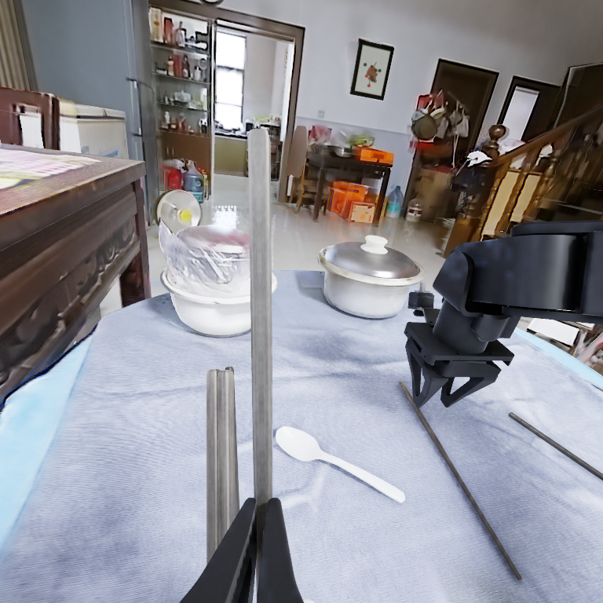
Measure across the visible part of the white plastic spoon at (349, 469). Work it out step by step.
Actual span ≈ 14.8 cm
Opposite edges: (276, 433), (405, 497)
Apparent span = √((405 − 276)² + (497 − 433)²) = 144 px
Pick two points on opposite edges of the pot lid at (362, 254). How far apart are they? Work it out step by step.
Actual span ≈ 17.3 cm
Opposite edges: (330, 249), (413, 262)
Apparent span = √((413 − 330)² + (262 − 249)²) = 84 px
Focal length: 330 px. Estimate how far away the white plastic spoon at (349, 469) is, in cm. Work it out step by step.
Distance from the camera = focal length × actual span ÷ apparent span = 330 × 14.8 ÷ 144 = 33.9 cm
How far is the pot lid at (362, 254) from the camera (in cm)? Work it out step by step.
Distance from the camera = focal length × actual span ÷ apparent span = 330 × 17.3 ÷ 84 = 68.0 cm
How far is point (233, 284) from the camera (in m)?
0.502
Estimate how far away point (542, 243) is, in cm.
25.4
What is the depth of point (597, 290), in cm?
23.8
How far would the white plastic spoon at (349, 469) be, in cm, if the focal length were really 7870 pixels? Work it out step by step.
Distance from the camera = focal length × actual span ÷ apparent span = 7870 × 14.8 ÷ 144 = 808.9 cm
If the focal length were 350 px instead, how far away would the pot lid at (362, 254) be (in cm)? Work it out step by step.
Distance from the camera = focal length × actual span ÷ apparent span = 350 × 17.3 ÷ 84 = 72.1 cm
